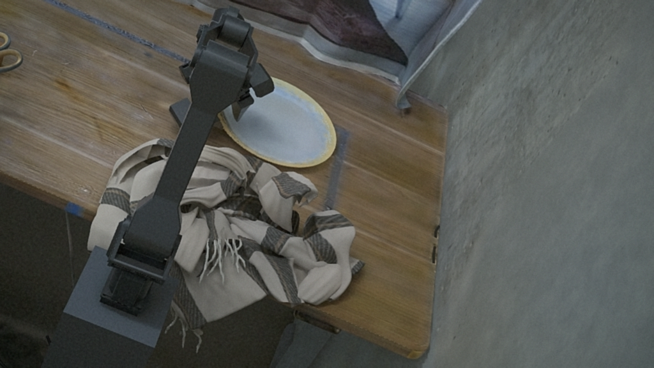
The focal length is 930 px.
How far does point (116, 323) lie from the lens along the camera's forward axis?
1.353 meters

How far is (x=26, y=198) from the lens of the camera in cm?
258.0

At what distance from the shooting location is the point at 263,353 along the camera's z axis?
8.382ft

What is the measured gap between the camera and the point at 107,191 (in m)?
1.502

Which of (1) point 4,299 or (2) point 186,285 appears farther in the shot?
(1) point 4,299

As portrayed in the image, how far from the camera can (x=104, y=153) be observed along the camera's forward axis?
1578mm

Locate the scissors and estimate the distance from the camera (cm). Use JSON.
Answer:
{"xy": [6, 45], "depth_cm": 145.5}

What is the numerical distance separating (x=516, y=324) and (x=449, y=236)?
44.8 cm

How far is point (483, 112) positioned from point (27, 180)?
0.912m

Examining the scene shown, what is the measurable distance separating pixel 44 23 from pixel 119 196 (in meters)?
0.450

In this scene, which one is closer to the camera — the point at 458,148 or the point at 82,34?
the point at 82,34

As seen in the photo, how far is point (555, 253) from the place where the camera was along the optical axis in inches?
51.47

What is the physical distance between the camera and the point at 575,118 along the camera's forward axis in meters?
1.456

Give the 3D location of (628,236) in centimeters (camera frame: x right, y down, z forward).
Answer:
(36.9, 6.5, 114.4)

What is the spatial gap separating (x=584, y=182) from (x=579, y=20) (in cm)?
41.9

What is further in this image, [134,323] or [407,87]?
[407,87]

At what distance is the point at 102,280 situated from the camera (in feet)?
4.578

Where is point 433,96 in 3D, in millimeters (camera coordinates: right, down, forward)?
(267, -219, 2340)
